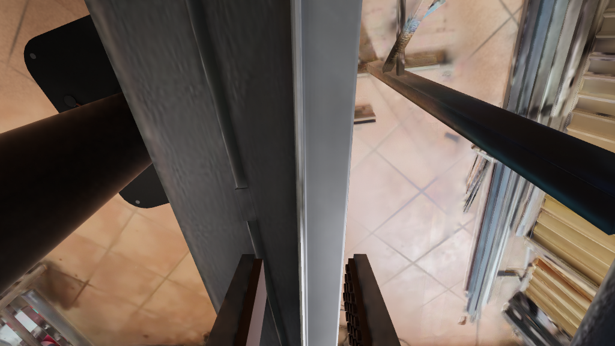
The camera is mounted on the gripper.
how far do the fingers have to go forward to get to the grey steel bar near (325, 46)
A rough figure will do. 1 in.
Tell me how to nudge the arm so it's aiming right at the grey steel bar near (325, 46). A rough figure will do. Right 0 in, then up 3 in.
Camera view: pixel (233, 190) left or right of the gripper? Left.
Should the end effector go left or right so it's aligned with pixel (274, 142)? Left.
State the distance between the gripper fingertips and pixel (299, 211). A rough figure will do. 1 in.
